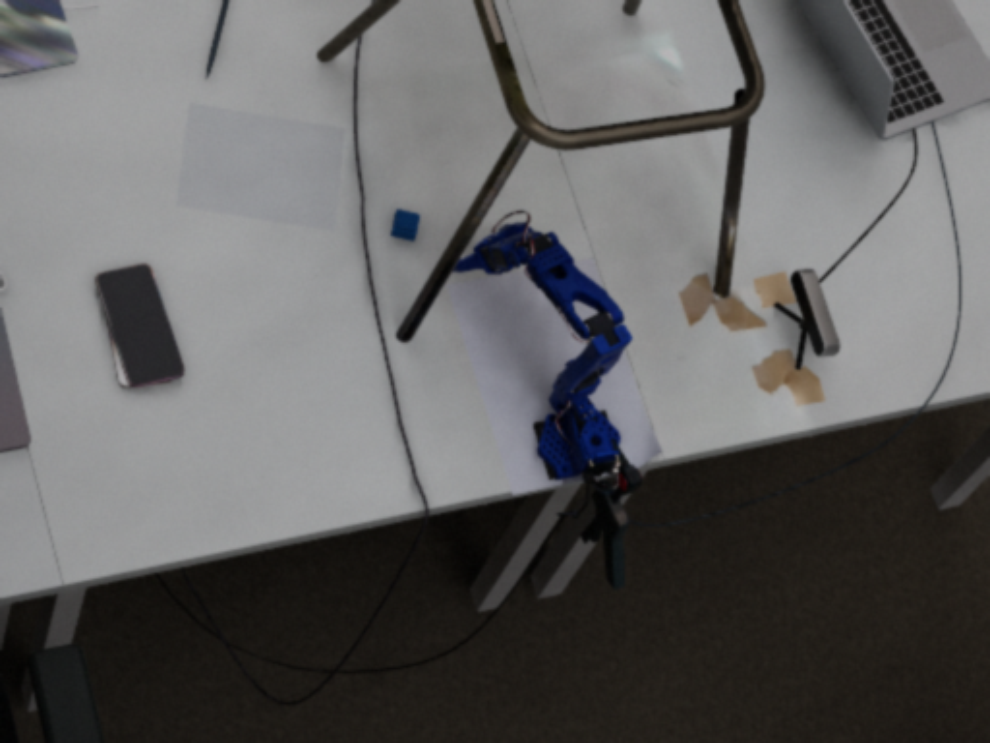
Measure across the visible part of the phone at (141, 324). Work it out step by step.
Actual span ≈ 7.5 cm
Edges: (112, 334), (167, 316)
Span in the image = √((167 − 112)² + (334 − 316)²) = 58 px
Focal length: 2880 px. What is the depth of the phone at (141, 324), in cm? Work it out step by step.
Distance from the camera = focal length × actual span / span in the image = 2880 × 7.5 / 58 = 372.4 cm
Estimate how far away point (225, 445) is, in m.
3.626
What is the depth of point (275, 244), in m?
3.759
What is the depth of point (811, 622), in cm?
453.1
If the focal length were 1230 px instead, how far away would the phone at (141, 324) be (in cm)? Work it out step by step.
Distance from the camera = focal length × actual span / span in the image = 1230 × 7.5 / 58 = 159.1 cm
